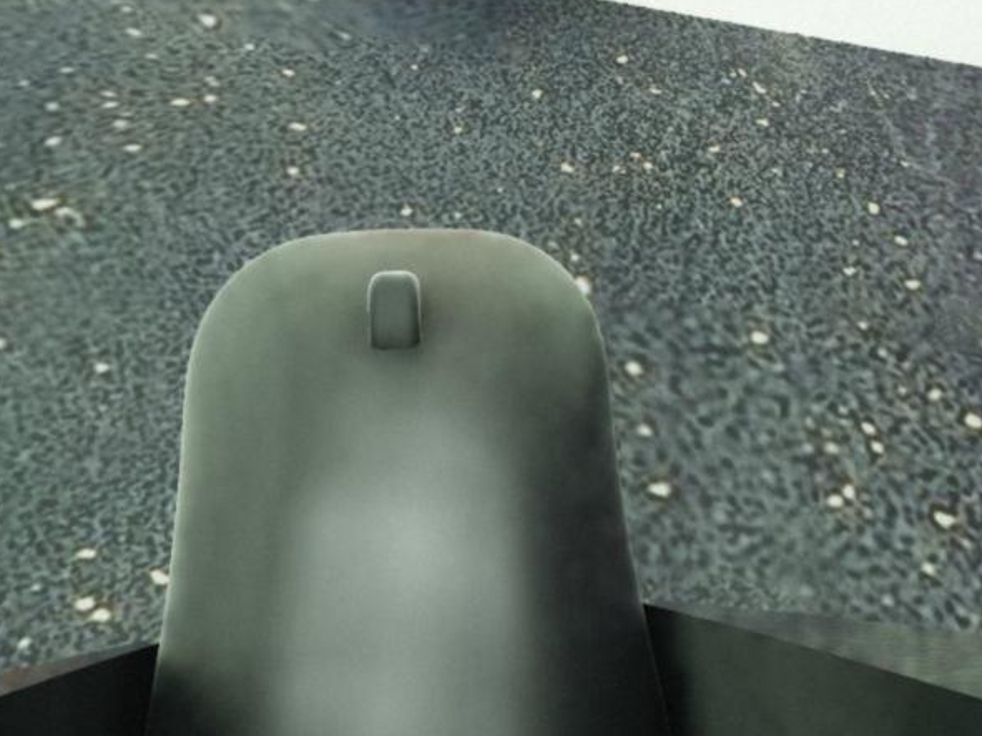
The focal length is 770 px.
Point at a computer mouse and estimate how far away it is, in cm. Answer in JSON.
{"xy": [397, 618], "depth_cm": 8.3}
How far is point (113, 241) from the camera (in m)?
0.304
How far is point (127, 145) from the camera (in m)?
0.323
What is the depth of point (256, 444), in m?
0.096
